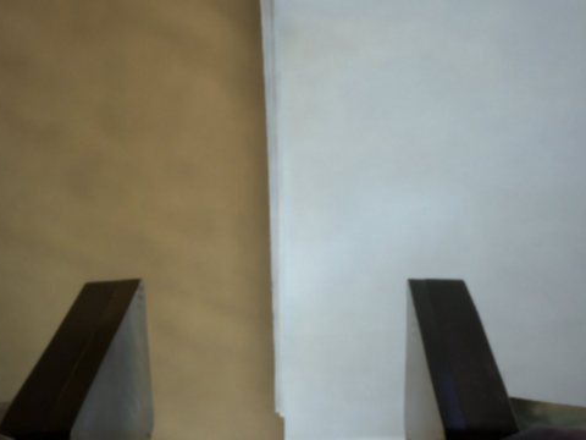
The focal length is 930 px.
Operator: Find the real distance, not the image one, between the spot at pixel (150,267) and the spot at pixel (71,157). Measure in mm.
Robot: 34 millimeters
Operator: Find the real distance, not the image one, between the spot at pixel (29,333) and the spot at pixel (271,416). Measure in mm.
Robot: 67 millimeters
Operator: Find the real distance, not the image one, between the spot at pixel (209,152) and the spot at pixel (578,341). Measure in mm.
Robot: 96 millimeters
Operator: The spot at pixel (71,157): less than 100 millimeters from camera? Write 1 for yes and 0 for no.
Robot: 0
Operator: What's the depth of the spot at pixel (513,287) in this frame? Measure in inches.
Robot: 8.0 inches
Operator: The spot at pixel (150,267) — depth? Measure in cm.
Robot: 22.5 centimeters
